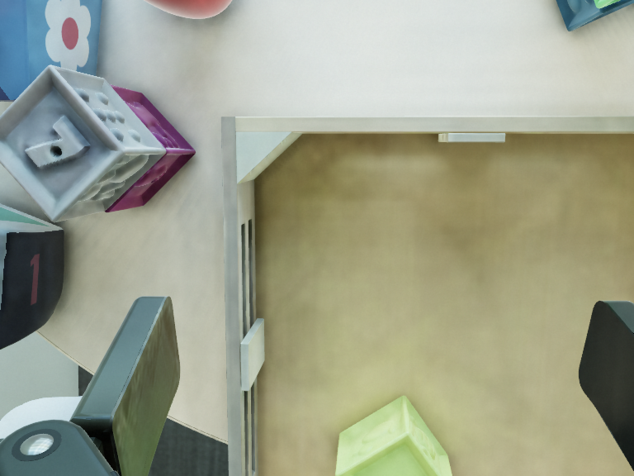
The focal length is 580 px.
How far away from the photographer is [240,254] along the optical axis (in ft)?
1.12

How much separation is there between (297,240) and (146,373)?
283 mm

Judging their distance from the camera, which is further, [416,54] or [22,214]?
[22,214]

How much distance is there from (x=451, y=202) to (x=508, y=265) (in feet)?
0.18

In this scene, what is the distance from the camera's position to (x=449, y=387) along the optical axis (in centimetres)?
38.8

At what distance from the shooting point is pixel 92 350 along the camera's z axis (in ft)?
1.36

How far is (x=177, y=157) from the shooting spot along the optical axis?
376 millimetres

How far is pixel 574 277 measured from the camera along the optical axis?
14.49 inches

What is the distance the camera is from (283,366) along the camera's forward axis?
0.40 m

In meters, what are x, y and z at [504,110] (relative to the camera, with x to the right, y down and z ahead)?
(0.117, -0.080, 0.361)

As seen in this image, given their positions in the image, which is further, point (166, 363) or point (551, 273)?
point (551, 273)

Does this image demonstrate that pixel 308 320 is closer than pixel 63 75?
No

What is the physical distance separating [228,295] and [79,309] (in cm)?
13.8

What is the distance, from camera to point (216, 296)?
400mm

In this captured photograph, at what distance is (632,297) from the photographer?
367 millimetres

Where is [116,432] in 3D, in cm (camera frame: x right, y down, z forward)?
(-3.0, 2.9, 8.5)

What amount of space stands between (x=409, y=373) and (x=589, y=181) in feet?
0.55
